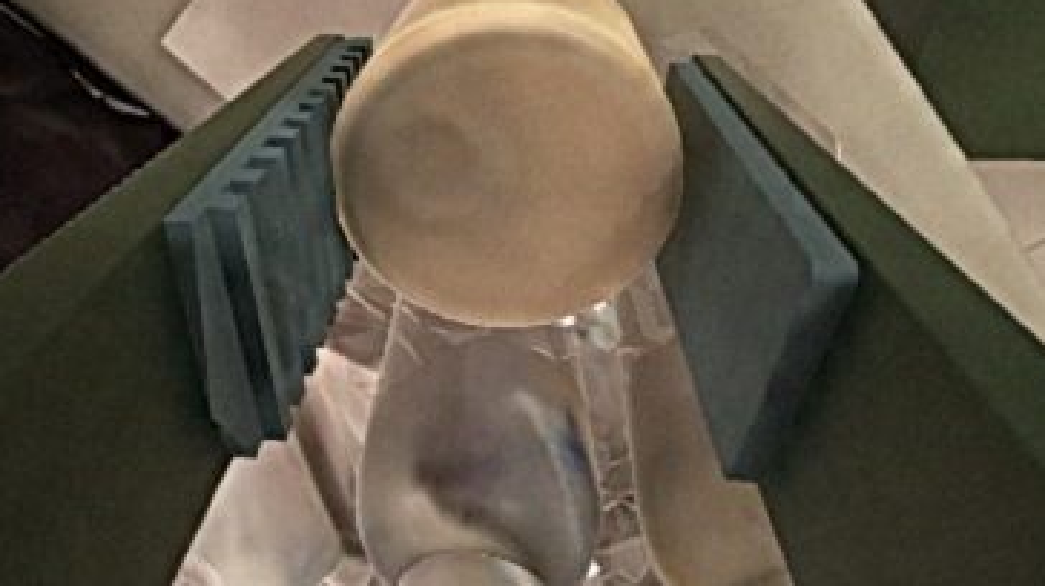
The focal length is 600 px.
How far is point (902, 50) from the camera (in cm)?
60.5
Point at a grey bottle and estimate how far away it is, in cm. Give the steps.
Location: (475, 403)
Opposite edges: (359, 457), (599, 483)
Size in the image = √((599 - 359)² + (483 - 457)²) = 241 px
True size ≈ 5.3 cm
Depth = focal length × true size / size in the image = 600 × 5.3 / 241 = 13.2 cm
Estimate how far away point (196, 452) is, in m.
0.045
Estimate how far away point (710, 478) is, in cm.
11.7
